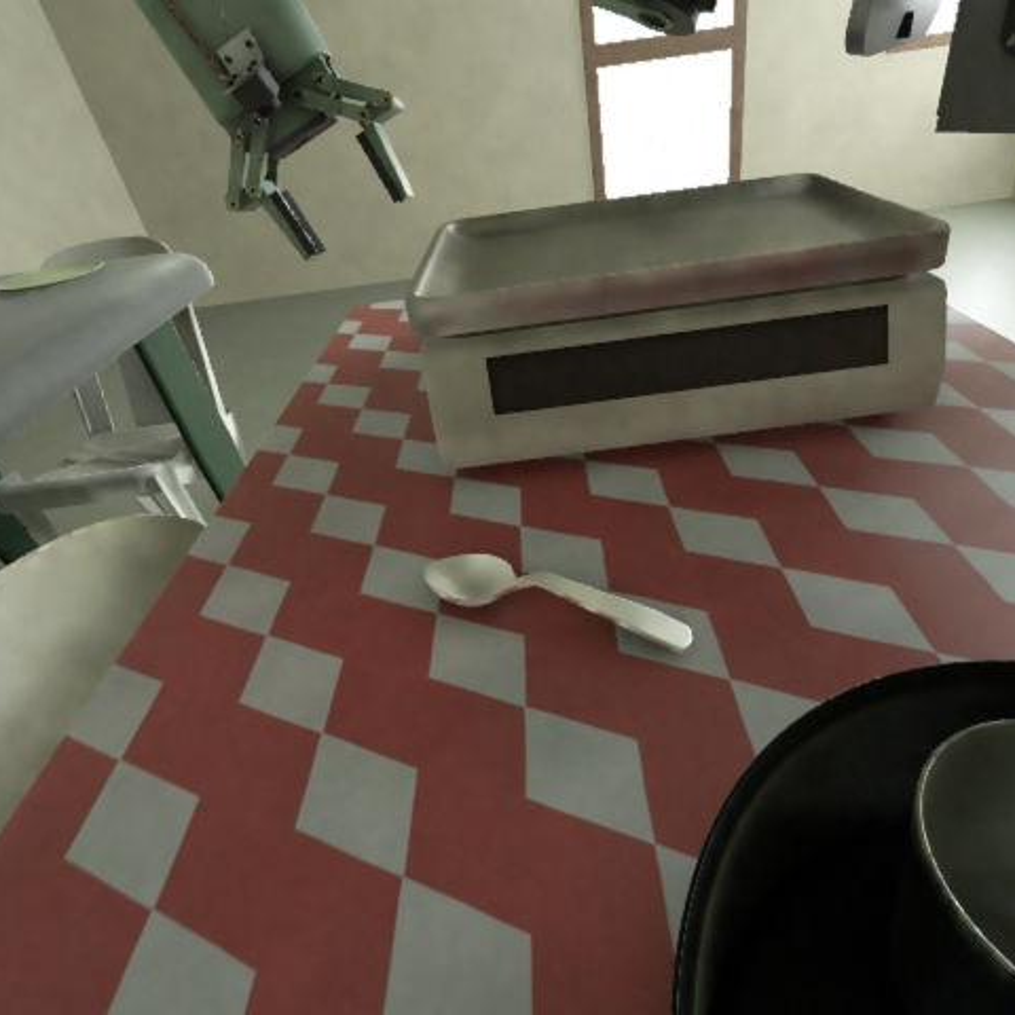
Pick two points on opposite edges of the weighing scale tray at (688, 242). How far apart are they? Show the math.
True size ≈ 34.2 cm
Opposite edges: (410, 282), (925, 213)
Size in pixels = sqrt((925 - 410)^2 + (282 - 213)^2) = 520 px
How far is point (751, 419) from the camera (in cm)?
41.6
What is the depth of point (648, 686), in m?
0.275
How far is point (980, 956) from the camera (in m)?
0.125
